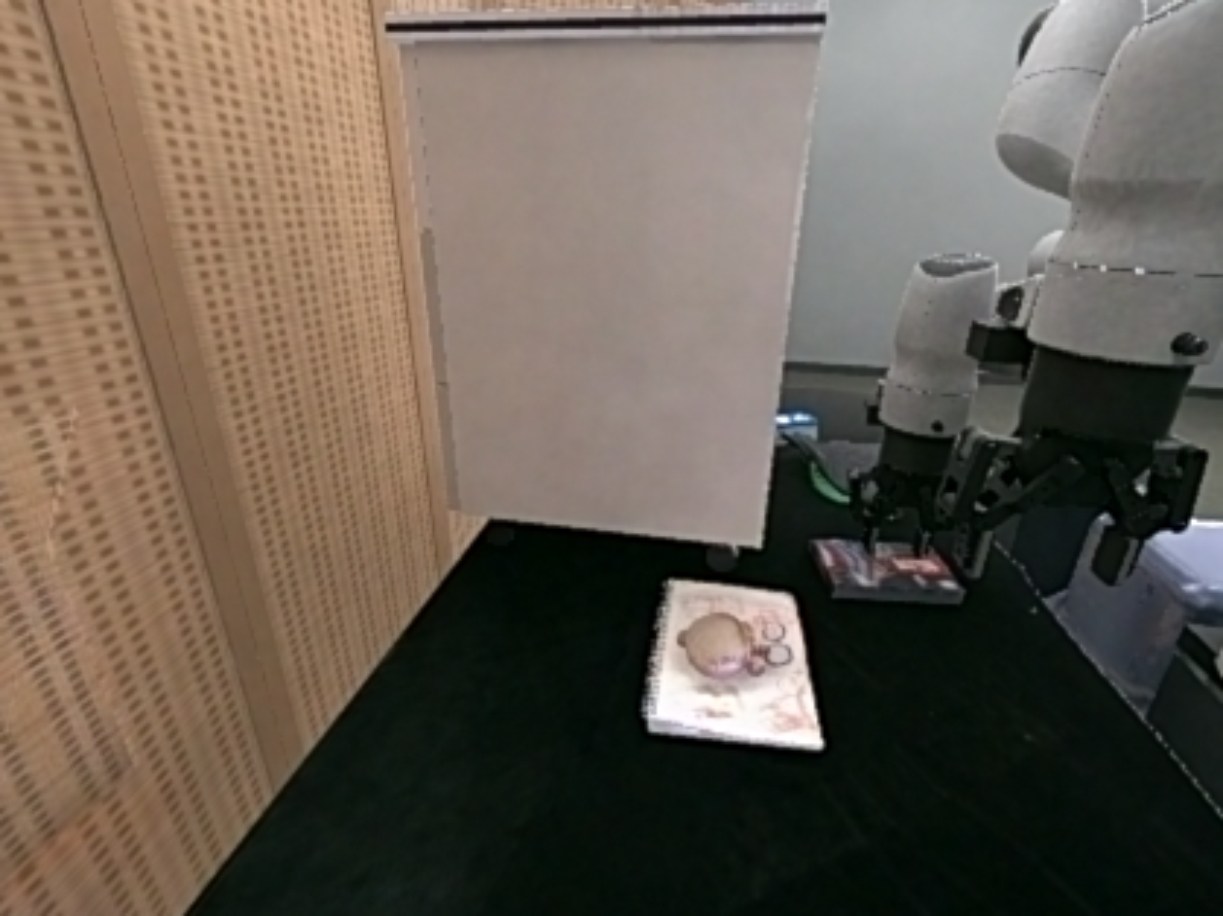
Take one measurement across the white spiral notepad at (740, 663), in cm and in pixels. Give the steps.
Actual size ≈ 14.4 cm
Edge pixels: (657, 654), (808, 671)
Size in the image = sqrt((808 - 657)^2 + (671 - 654)^2) = 152 px
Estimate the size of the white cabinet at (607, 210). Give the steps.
Actual size ≈ 52.4 cm
Edge pixels: (607, 8), (607, 530)
Size in the image = 530 - 8 = 522 px
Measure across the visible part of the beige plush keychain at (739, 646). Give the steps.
Actual size ≈ 10.7 cm
Edge pixels: (680, 646), (788, 646)
Size in the image = 788 - 680 = 108 px
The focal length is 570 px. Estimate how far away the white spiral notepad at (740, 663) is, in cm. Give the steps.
Distance from the camera = focal length * actual size / size in the image = 570 * 14.4 / 152 = 54.0 cm
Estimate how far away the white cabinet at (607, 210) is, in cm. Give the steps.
Distance from the camera = focal length * actual size / size in the image = 570 * 52.4 / 522 = 57.2 cm
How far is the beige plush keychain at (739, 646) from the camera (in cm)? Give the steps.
Distance from the camera = focal length * actual size / size in the image = 570 * 10.7 / 108 = 56.5 cm
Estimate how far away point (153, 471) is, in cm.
58.9
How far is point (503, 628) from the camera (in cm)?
59.9
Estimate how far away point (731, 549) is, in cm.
68.6
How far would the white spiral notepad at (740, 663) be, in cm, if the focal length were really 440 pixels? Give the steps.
Distance from the camera = focal length * actual size / size in the image = 440 * 14.4 / 152 = 41.7 cm
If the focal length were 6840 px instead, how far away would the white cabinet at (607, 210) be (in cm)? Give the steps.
Distance from the camera = focal length * actual size / size in the image = 6840 * 52.4 / 522 = 686.6 cm
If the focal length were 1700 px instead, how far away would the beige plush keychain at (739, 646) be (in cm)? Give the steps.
Distance from the camera = focal length * actual size / size in the image = 1700 * 10.7 / 108 = 168.4 cm
